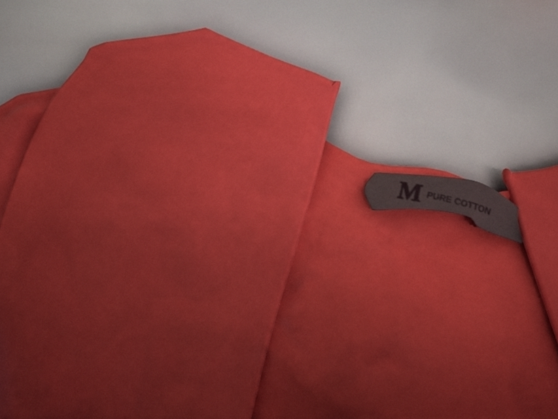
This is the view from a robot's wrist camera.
From the viewpoint of this photo, the point at (131, 347) is 7.8 inches away.
From the viewpoint of this photo, the point at (204, 84) is 9.0 inches away.
From the viewpoint of this photo, the point at (551, 281) is 8.0 inches away.
From the viewpoint of this photo, the point at (511, 370) is 7.9 inches away.
From the viewpoint of this photo, the point at (78, 298) is 7.9 inches away.
From the viewpoint of this photo, the point at (252, 327) is 8.0 inches away.
The camera is separated from the point at (525, 322) by 8.1 inches.
